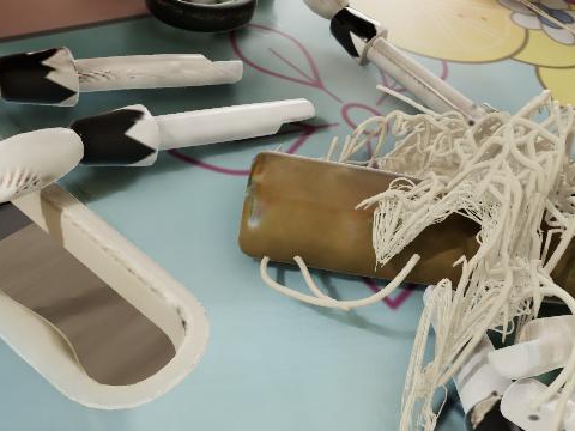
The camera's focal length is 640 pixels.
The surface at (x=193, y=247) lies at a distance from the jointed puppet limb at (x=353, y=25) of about 103 mm.
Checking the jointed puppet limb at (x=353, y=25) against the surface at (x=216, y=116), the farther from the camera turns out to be the jointed puppet limb at (x=353, y=25).
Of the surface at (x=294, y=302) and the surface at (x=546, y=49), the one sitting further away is the surface at (x=546, y=49).
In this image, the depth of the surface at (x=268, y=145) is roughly 172 mm.
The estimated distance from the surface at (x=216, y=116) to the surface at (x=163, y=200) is 26 mm.
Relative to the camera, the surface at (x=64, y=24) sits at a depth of 190 mm.
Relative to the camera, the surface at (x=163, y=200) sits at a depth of 148 mm.
